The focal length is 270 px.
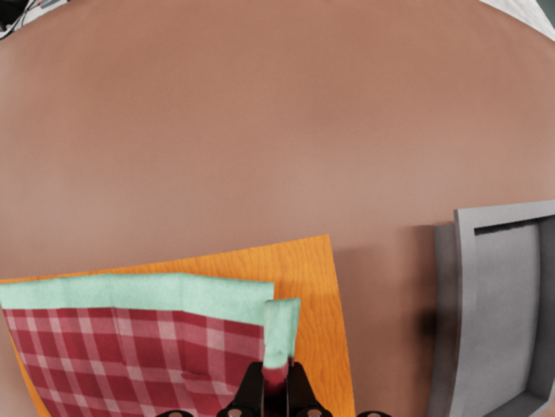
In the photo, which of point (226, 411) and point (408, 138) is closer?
point (226, 411)

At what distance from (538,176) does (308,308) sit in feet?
1.619

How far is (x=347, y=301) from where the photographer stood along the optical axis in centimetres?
28.4

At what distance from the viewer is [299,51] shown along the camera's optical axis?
326 mm

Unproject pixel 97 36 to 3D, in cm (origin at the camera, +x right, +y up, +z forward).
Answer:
(-31.6, 30.1, 32.4)

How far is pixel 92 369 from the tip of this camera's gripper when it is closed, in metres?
0.185

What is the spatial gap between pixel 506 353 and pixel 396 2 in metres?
0.638

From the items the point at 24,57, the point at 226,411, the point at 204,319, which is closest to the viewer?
the point at 226,411

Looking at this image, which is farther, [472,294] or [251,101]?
[251,101]

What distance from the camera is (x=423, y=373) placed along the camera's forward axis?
10.76 inches

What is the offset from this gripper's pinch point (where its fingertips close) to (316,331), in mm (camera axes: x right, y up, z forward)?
(30, -11, 77)

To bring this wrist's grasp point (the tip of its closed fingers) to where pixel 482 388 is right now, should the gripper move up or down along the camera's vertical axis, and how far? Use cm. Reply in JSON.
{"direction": "down", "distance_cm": 20.2}

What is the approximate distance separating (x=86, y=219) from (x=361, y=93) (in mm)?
398

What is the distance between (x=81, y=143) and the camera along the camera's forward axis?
297 millimetres

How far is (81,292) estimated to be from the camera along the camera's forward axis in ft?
0.584

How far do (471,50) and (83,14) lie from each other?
0.765 m

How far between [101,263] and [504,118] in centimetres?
66.1

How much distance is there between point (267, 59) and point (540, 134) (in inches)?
21.50

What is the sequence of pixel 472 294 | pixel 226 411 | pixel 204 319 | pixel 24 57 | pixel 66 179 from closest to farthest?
pixel 226 411 < pixel 204 319 < pixel 472 294 < pixel 66 179 < pixel 24 57

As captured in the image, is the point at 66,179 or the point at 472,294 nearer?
the point at 472,294

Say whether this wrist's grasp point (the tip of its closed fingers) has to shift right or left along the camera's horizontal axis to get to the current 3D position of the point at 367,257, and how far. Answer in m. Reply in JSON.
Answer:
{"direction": "right", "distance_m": 0.104}

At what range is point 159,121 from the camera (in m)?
0.305

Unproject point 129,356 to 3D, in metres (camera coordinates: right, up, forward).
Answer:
(-0.121, -0.121, 0.172)

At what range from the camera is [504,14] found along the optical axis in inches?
15.31

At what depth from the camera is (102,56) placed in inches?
12.50

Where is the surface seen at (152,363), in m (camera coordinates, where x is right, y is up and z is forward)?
(-0.099, -0.123, 0.171)

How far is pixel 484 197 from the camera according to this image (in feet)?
1.015
